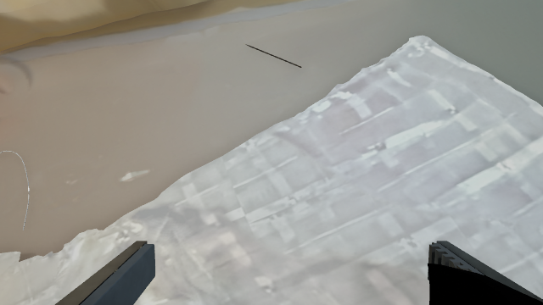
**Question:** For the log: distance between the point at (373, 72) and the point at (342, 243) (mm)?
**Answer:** 122

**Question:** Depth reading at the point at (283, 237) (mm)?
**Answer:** 175

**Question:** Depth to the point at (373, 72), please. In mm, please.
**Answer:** 225

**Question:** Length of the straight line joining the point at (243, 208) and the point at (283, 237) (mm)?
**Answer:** 28

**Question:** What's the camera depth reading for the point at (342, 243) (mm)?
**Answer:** 173

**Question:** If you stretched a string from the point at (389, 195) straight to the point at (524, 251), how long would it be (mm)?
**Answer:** 73

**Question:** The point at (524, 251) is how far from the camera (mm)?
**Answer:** 169

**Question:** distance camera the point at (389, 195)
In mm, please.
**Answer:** 185

